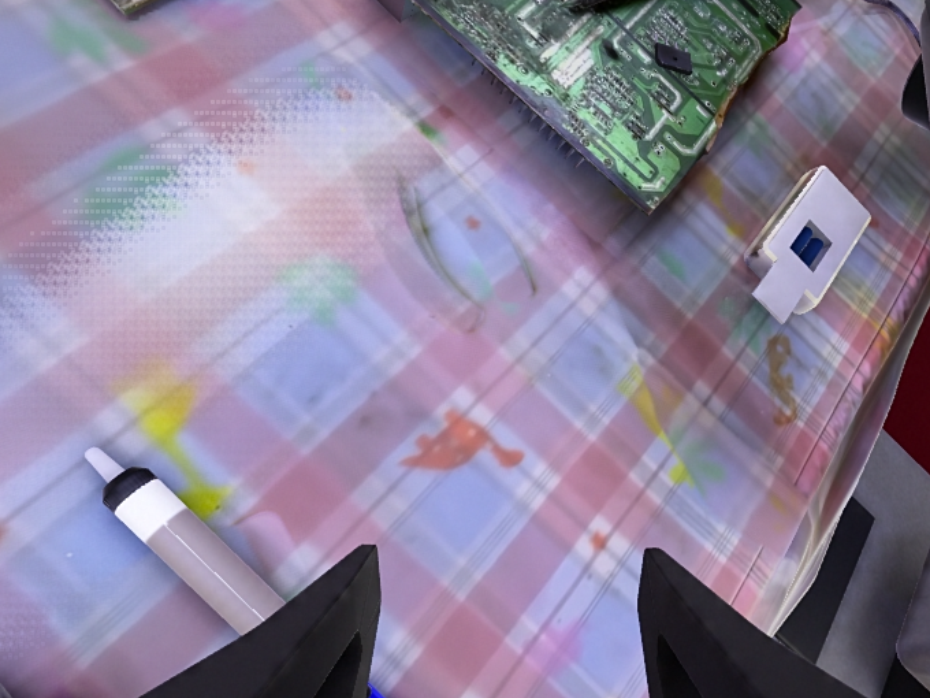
Input: How far must the end effector travel sideways and vertically to aim directly at the black electronic component located at (670,60) in centimeters? Spell it out.
Output: Right by ten centimetres; up by ten centimetres.
Input: Where along the depth axis is the black electronic component located at (670,60), counting from the camera in centimeters? Spell it out.
Output: Thirty-eight centimetres.
Input: I need to line up with the spot at (67,331). How far sideways in centimeters? Spell it out.
Output: Left by nineteen centimetres.
Input: how far r the fingers from the spot at (168,559)
In centimeters, please. Spell it out.
Output: Nineteen centimetres.
Input: How far must I translate sideways so my jaws align with the spot at (376,270) in centimeters? Spell it out.
Output: Left by seven centimetres.
Input: Work out how far the spot at (376,270) is from the camera's viewpoint. In centimeters, please. Spell it out.
Output: Thirty-two centimetres.
